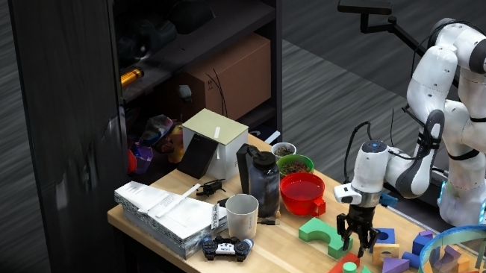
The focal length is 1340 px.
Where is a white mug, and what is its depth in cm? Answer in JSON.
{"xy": [243, 212], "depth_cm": 405.9}
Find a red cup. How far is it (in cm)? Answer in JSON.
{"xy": [307, 194], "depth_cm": 413.6}
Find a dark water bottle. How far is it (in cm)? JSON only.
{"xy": [268, 204], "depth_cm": 407.5}
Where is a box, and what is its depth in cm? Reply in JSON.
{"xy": [231, 130], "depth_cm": 421.8}
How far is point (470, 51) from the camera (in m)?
3.698
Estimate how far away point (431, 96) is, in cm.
370.3
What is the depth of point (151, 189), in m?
4.112
